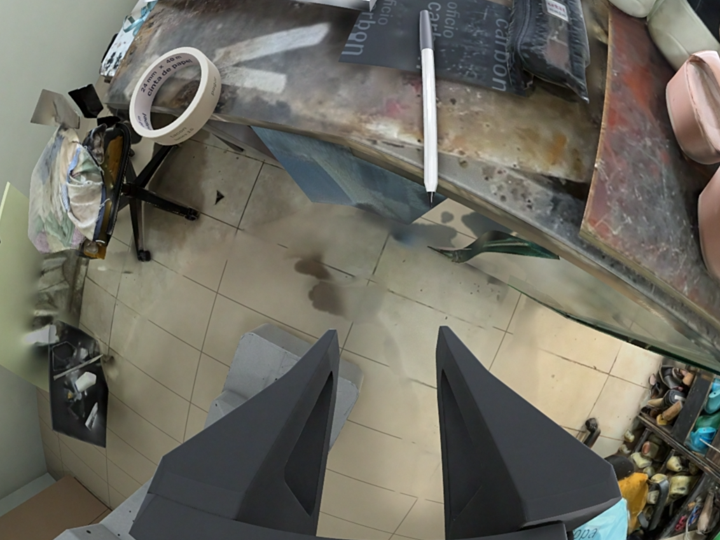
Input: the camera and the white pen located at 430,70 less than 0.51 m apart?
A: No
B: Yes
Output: B
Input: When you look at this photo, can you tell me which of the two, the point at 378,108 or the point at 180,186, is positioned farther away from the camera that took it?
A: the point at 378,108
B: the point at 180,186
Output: B
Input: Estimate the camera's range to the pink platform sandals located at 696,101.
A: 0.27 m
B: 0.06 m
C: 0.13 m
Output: C
